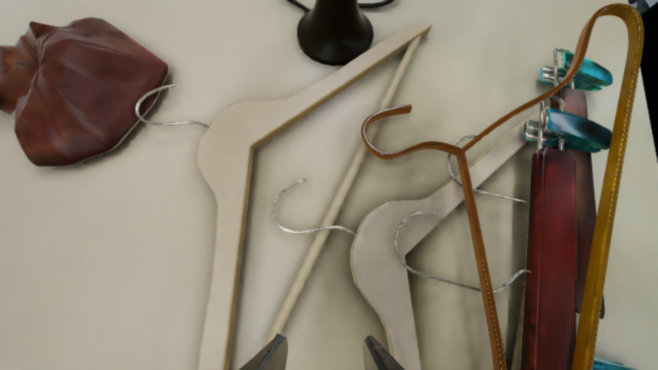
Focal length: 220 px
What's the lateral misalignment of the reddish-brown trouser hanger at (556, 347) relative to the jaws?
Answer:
right: 155 millimetres
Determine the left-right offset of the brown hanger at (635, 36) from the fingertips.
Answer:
right: 279 millimetres
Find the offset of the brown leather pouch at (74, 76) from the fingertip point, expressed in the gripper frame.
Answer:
left: 223 millimetres, up: 127 millimetres and forward: 141 millimetres
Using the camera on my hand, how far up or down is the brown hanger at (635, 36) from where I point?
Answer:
up: 161 millimetres
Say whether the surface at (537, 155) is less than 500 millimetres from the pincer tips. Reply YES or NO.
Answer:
YES
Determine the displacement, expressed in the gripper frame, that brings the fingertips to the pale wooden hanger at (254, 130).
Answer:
left: 69 millimetres, up: 81 millimetres and forward: 137 millimetres
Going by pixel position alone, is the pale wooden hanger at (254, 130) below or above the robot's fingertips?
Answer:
above
